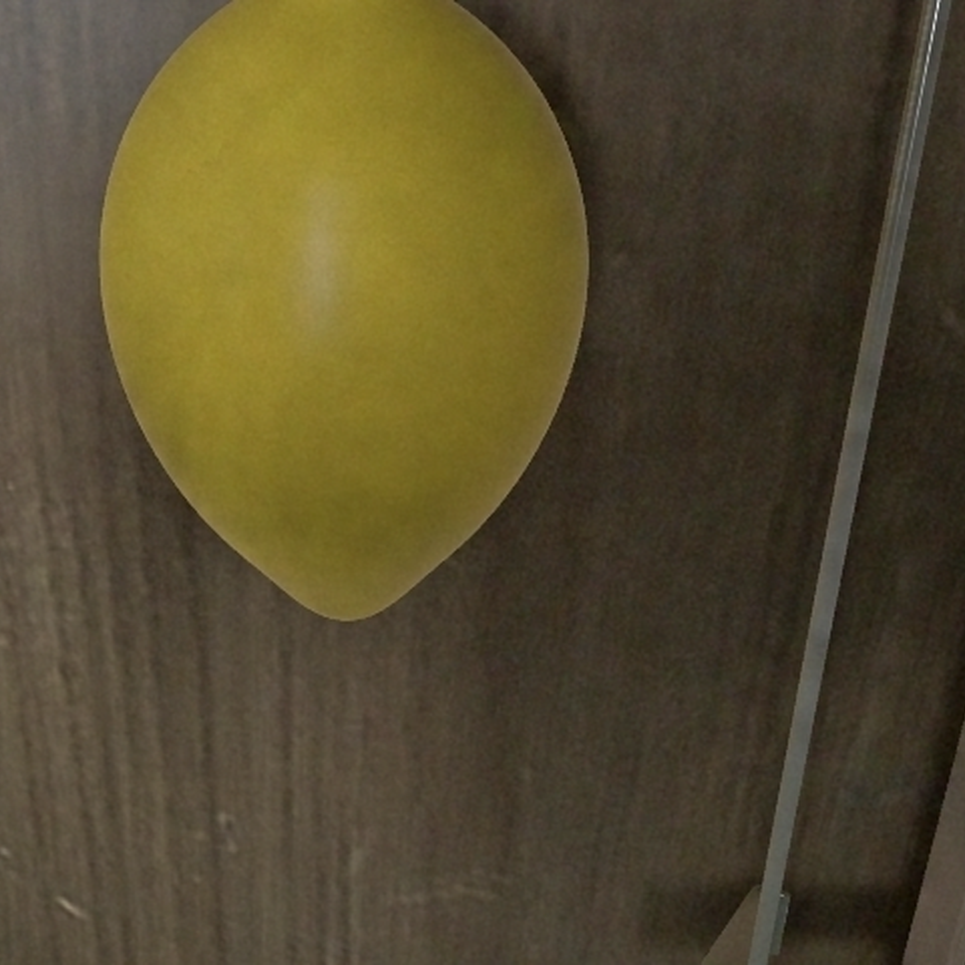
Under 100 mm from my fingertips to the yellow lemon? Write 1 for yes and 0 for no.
1
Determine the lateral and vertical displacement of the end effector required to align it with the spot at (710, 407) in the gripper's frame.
right by 56 mm, down by 44 mm
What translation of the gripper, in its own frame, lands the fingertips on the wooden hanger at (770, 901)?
right by 68 mm, down by 119 mm, forward by 113 mm
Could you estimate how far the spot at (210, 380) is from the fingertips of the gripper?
~88 mm
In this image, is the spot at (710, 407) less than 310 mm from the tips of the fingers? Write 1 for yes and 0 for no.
1
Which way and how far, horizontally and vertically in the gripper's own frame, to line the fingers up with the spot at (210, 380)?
left by 14 mm, down by 11 mm
